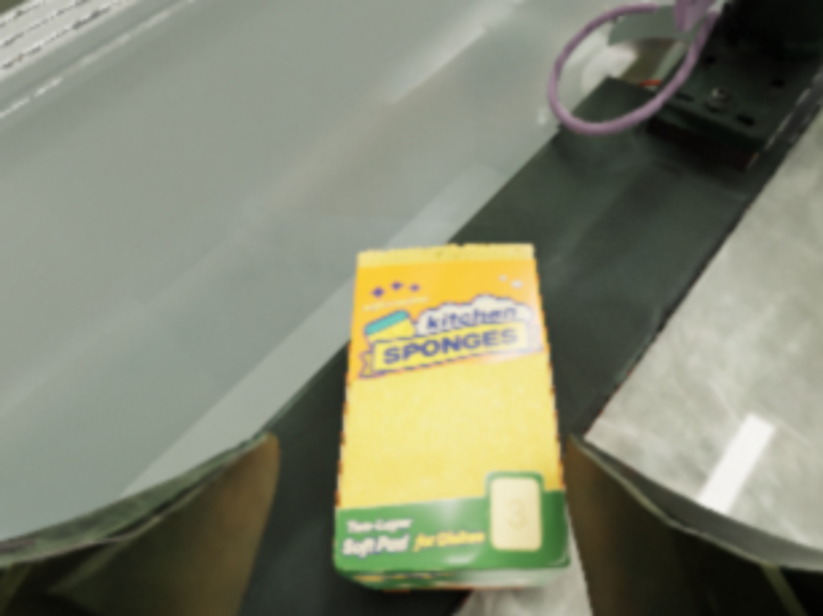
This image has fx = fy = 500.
The side of the gripper that the surface at (735,33) is on is the right.
To line the gripper up with the surface at (703,349), it needs to move thirteen centimetres right.
The surface at (765,464) lies roughly seventeen centimetres from the fingertips.
The distance from the camera to the surface at (703,349) is twenty-five centimetres.
